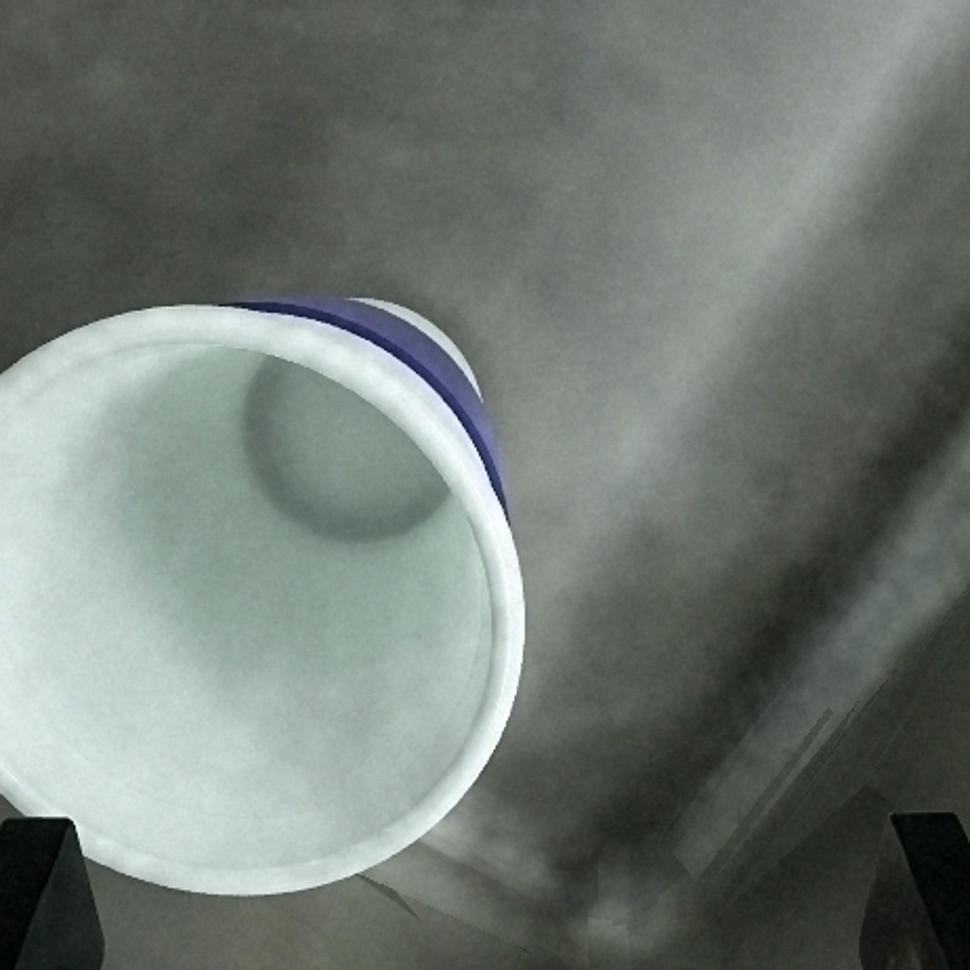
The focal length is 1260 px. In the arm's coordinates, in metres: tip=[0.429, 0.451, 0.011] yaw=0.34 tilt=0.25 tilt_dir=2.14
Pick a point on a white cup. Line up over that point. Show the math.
White cup: pixel (164, 637)
Spot straight below the gripper: (499, 684)
Error right in the image ≈ -0.069 m
Error up in the image ≈ -0.017 m (as if seen from straight overhead; perspective puts the point's pixel above the landing spot)
Image right, in the arm's axes = (cos(yaw), sin(yaw)) = (cos(0.34), sin(0.34)) = (0.943, 0.333)
Image up, in the arm's axes = (-sin(yaw), cos(yaw)) = (-0.333, 0.943)
Move = error right × image right + error up × image up = -0.069 × (0.943, 0.333) + (-0.017) × (-0.333, 0.943) = (-0.059, -0.039) m
Goal = tip + move = (0.429, 0.451) + (-0.059, -0.039) = (0.370, 0.412) m
Length of the move = √((-0.059)² + (-0.039)²) = 0.071 m
Already lined up (within 0.02 m)? 0.071 ≥ 0.02, so no
